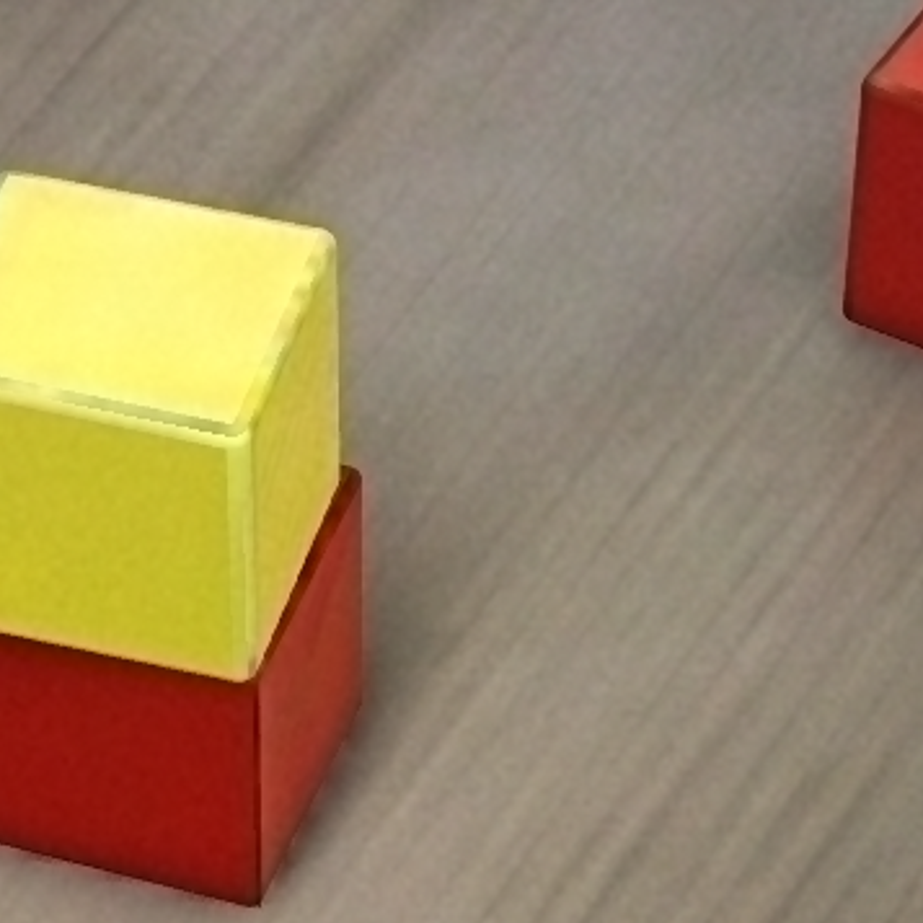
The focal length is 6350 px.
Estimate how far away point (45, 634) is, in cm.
54.7
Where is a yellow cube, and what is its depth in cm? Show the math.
Position in the image: (96, 363)
Endpoints: (76, 648), (161, 199)
Span in the image = √((161 - 76)² + (648 - 199)²) = 457 px
Physical span ≈ 3.9 cm
Depth = focal length · physical span / span in the image = 6350 · 3.9 / 457 = 54.2 cm
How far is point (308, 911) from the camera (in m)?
0.565
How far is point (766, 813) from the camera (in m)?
0.572
